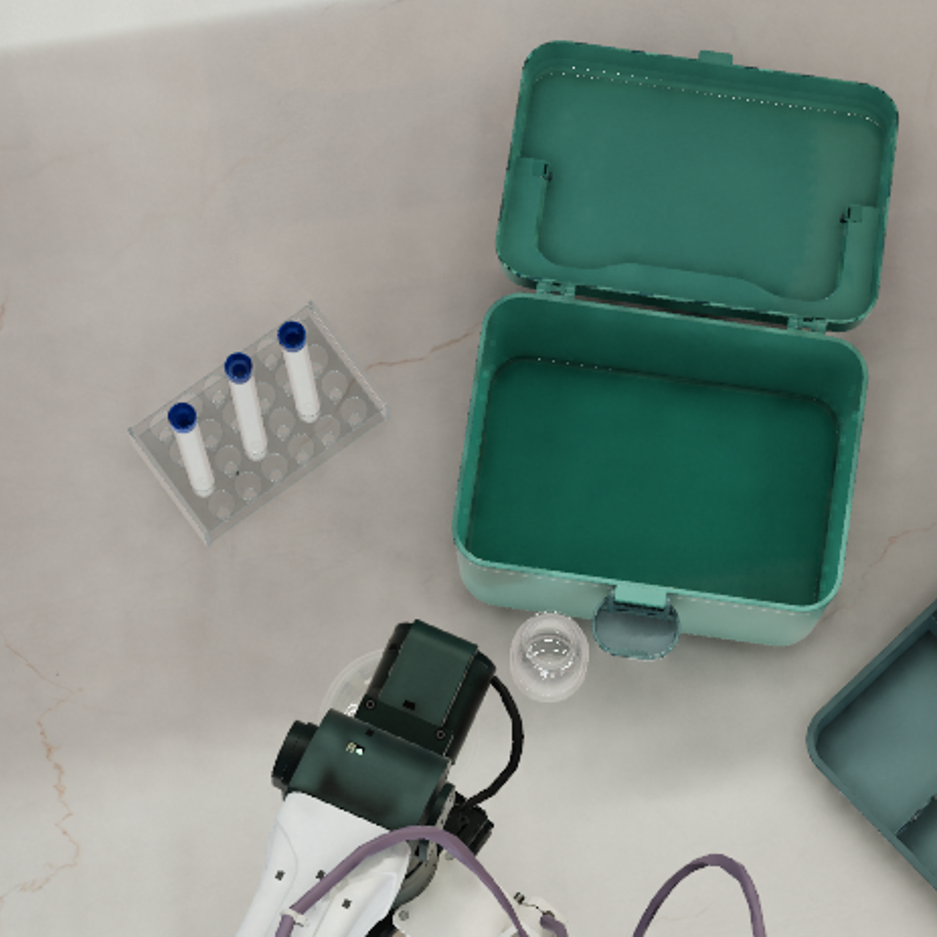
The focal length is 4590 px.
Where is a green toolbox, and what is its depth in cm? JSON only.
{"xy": [735, 423], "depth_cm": 263.5}
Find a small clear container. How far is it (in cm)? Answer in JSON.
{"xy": [535, 648], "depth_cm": 260.0}
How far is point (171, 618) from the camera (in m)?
2.606
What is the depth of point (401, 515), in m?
2.622
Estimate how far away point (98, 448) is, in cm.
262.8
